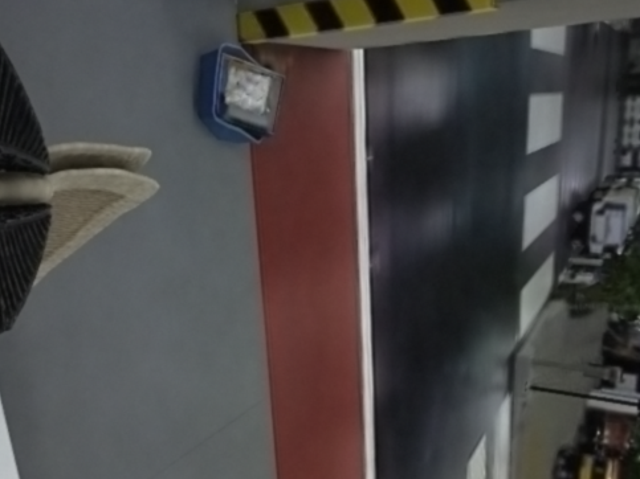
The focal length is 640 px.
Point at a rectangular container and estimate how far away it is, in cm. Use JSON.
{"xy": [261, 122], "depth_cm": 200.6}
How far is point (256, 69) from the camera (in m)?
1.959
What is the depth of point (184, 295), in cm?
192.8
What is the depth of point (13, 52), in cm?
136.8
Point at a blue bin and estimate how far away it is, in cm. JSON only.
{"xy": [206, 84], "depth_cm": 186.3}
